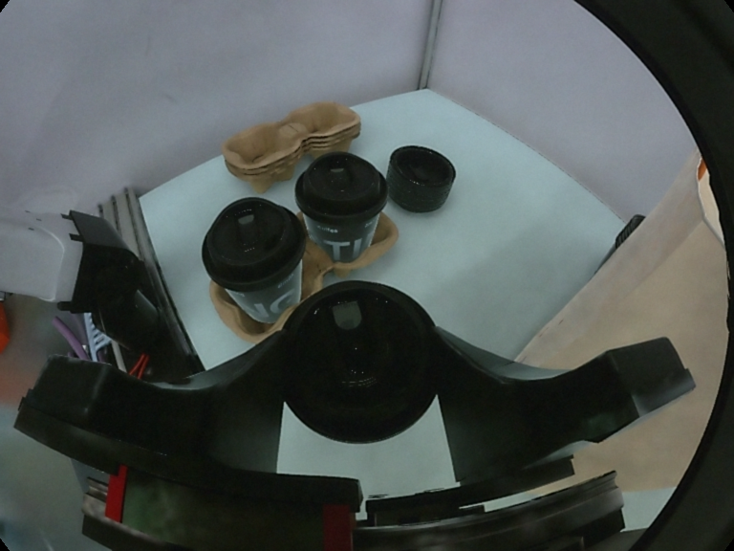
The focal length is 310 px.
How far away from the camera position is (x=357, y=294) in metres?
0.162

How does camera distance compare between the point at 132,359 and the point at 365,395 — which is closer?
the point at 365,395

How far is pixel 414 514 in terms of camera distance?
0.061m

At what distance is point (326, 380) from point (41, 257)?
8.58 inches

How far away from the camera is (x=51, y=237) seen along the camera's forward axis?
13.7cm

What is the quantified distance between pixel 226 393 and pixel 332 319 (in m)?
0.089

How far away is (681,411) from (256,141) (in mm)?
527

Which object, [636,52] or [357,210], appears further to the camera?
[357,210]

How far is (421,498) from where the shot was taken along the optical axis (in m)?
0.064

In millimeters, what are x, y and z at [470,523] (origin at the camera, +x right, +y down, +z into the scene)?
(13, 30, 28)

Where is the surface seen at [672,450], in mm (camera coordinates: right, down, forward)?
(147, 84, 80)

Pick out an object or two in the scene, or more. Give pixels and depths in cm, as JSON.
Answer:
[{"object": "black cup lid", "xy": [335, 193], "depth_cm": 26.5}, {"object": "black sip lid", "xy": [372, 377], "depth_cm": 13.8}, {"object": "pulp cup carrier", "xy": [276, 135], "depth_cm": 42.2}]

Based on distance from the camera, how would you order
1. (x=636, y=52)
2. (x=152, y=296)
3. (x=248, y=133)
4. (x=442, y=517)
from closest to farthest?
(x=636, y=52), (x=442, y=517), (x=152, y=296), (x=248, y=133)

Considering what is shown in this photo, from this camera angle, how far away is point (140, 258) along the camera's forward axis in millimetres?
351

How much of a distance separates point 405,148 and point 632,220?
313 millimetres

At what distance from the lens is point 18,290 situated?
0.120m

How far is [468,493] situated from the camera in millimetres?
64

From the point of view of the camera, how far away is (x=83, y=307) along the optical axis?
0.578 ft
